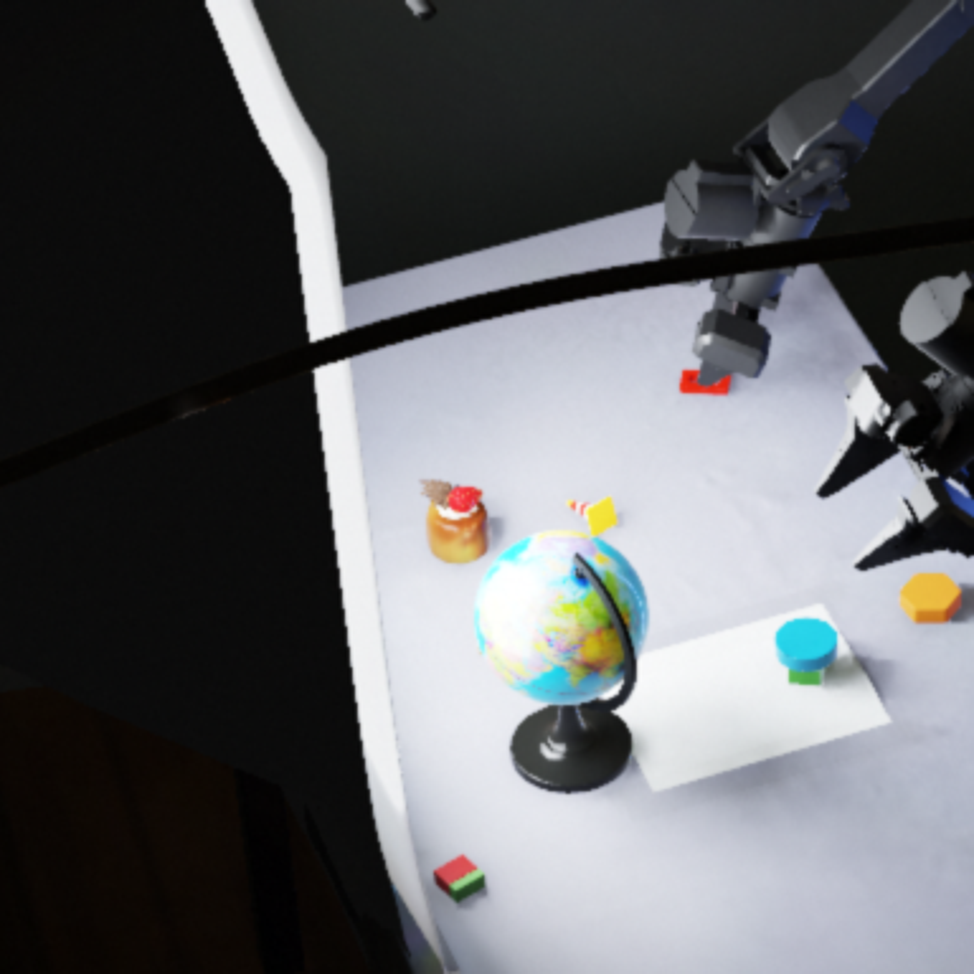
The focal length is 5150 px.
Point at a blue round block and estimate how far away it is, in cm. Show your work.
Position in the image: (797, 637)
Opposite edges: (774, 644), (836, 644)
Size in pixels = 836 − 774 = 62 px
Actual size ≈ 5.0 cm
Depth = focal length × actual size / size in pixels = 5150 × 5.0 / 62 = 415.3 cm
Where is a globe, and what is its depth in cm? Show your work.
Position in the image: (566, 615)
Opposite edges: (485, 662), (638, 662)
Size in pixels = 638 − 485 = 153 px
Actual size ≈ 12.4 cm
Depth = focal length × actual size / size in pixels = 5150 × 12.4 / 153 = 417.4 cm
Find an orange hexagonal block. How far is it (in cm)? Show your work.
Position in the image: (937, 597)
Opposite edges: (901, 598), (961, 598)
Size in pixels = 961 − 901 = 60 px
Actual size ≈ 4.9 cm
Depth = focal length × actual size / size in pixels = 5150 × 4.9 / 60 = 420.6 cm
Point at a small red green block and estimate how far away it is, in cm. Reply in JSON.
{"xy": [450, 878], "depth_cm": 405.3}
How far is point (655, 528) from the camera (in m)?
4.37
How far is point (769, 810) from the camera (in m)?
4.10
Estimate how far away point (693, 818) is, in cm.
410.2
